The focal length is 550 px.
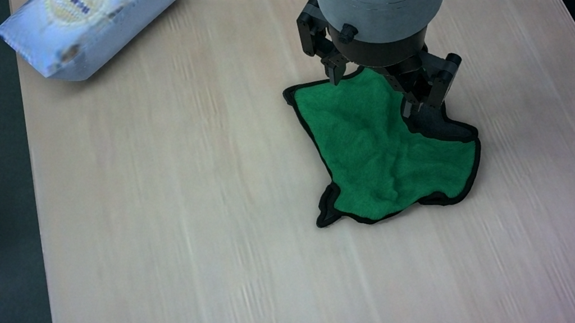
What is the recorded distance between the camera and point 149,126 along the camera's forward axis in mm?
700

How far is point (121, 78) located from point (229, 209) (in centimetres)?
23.9

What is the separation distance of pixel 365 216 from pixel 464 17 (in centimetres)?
29.0

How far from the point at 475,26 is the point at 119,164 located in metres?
0.47

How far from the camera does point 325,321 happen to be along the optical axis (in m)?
0.59

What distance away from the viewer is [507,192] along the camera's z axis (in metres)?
0.61

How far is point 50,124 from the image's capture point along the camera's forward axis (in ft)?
2.36

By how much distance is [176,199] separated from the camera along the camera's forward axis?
0.66 meters

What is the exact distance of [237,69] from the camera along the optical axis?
2.331 ft

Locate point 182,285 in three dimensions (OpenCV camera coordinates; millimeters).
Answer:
(-119, 141, 628)

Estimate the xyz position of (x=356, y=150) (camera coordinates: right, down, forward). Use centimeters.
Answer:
(7.8, -1.3, 62.4)

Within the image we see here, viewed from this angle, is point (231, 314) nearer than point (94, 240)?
Yes

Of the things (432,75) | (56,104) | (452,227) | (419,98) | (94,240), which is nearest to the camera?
(432,75)

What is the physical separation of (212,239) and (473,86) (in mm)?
359

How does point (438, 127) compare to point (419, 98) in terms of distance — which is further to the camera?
point (438, 127)

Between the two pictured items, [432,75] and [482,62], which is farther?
[482,62]

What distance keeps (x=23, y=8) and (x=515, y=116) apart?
0.62 meters

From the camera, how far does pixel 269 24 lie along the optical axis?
72.6cm

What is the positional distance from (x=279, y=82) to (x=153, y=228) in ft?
0.78

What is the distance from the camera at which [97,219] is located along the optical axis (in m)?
0.67

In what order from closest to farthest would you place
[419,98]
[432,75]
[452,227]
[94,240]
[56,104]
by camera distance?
[432,75], [419,98], [452,227], [94,240], [56,104]

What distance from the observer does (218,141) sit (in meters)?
0.68

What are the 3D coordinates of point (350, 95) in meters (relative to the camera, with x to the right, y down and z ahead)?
(0.073, -0.078, 0.647)
